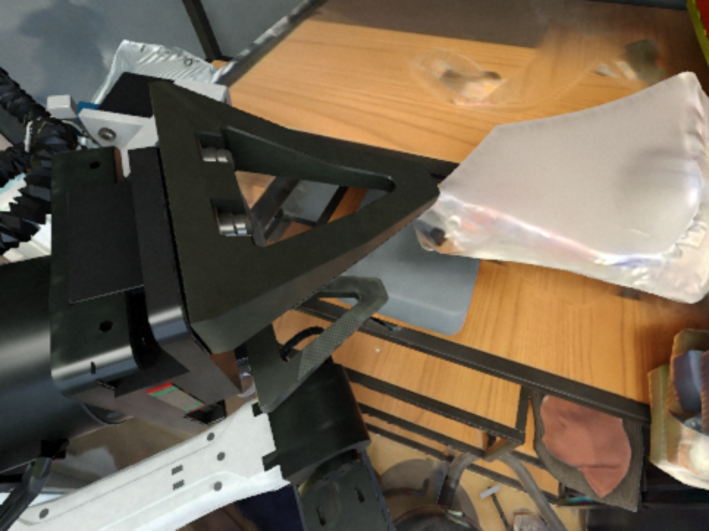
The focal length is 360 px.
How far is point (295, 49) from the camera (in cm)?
34.8
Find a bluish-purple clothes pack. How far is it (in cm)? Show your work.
Location: (686, 370)
Endpoints: (684, 352), (689, 427)
Apparent size = √((689 - 684)² + (427 - 352)²) = 75 px
Actual size ≈ 7.6 cm
Distance from the camera = focal length × actual size / apparent size = 360 × 7.6 / 75 = 36.5 cm
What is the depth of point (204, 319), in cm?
6.3
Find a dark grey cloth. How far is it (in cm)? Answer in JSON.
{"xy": [560, 471], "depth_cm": 72.5}
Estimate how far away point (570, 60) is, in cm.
32.2
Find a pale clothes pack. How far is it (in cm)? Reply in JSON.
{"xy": [527, 192], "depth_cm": 19.0}
